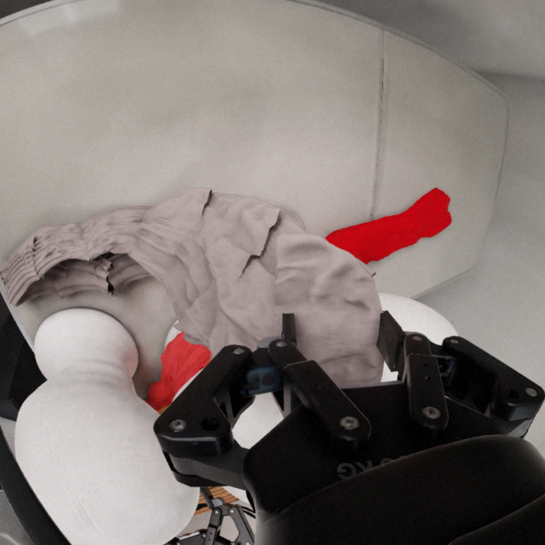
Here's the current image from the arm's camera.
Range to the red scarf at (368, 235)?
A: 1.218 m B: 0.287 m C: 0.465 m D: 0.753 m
C
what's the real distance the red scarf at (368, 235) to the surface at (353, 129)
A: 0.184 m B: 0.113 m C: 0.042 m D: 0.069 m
A
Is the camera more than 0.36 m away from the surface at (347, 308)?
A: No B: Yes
A
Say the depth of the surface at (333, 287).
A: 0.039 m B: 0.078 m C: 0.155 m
C
